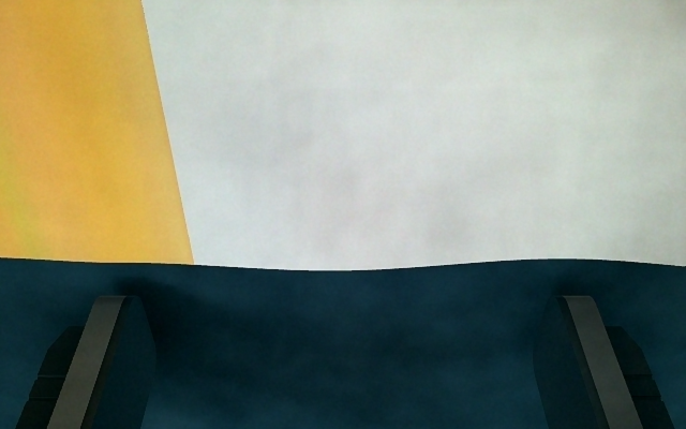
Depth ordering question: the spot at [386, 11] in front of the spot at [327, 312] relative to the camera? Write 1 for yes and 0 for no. 1
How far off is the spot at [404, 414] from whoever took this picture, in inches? Approx. 6.0 inches.
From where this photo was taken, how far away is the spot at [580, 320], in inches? Approx. 4.5 inches.
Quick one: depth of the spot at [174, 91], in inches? Approx. 3.5 inches.
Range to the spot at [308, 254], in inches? Approx. 4.2 inches.
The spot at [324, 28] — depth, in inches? Approx. 3.2 inches.
